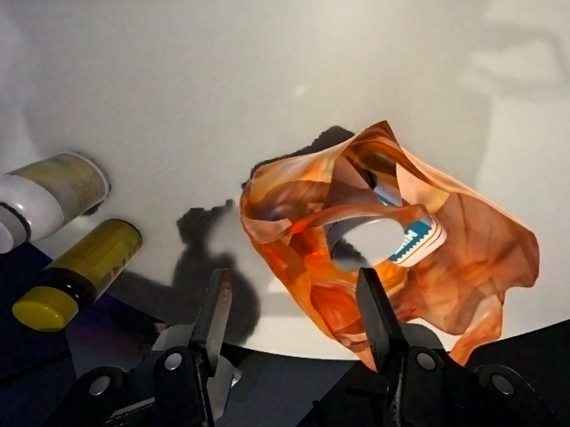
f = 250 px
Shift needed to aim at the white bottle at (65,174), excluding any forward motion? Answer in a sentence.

I'd say 19.3 centimeters to the left and 0.9 centimeters up.

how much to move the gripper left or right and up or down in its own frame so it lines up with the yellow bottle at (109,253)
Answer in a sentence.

To center the yellow bottle at (109,253) on the tool axis, the gripper moves 17.7 centimeters to the left and 6.8 centimeters down.

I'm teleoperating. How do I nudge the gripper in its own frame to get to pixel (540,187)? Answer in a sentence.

Using the gripper's own axes, the move from the fingertips to pixel (540,187) is 24.8 centimeters to the right, 1.3 centimeters down and 13.1 centimeters forward.

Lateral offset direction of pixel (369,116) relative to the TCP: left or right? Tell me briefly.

Going by the photo, right.

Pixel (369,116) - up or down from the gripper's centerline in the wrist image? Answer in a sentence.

It's up.

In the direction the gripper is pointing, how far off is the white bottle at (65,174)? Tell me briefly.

10.8 centimeters in the pointing direction.

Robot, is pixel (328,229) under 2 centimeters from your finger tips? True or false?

False

